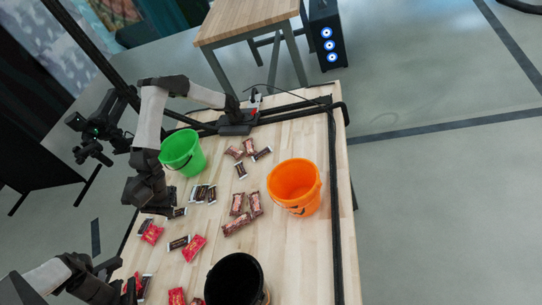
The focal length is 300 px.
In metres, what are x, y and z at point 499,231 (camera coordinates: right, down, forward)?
(1.115, 0.386, 1.473)

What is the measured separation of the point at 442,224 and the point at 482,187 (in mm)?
319

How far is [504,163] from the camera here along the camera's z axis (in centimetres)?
168.7

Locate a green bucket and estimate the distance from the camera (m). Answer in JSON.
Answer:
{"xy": [184, 153], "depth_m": 1.220}

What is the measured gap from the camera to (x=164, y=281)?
89.5 centimetres

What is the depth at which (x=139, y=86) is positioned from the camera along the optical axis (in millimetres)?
885

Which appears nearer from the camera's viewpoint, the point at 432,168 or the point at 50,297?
the point at 432,168

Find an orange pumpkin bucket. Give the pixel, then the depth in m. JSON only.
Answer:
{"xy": [300, 188], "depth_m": 0.947}

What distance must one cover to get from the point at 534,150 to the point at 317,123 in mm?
1411

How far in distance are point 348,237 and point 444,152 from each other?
1.395m

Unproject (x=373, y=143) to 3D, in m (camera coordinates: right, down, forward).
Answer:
(0.716, -0.064, 2.099)

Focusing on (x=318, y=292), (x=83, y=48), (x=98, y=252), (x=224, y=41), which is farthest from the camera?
(x=98, y=252)

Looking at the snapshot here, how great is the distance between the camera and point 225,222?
96.3cm

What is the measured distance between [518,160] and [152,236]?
1907mm

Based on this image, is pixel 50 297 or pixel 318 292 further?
pixel 50 297

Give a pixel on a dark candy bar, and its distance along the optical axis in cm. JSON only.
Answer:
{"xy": [142, 294], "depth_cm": 87.7}

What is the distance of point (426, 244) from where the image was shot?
1547mm

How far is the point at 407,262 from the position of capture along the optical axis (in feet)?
4.992

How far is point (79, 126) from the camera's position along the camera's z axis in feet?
4.030

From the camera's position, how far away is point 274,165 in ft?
3.464
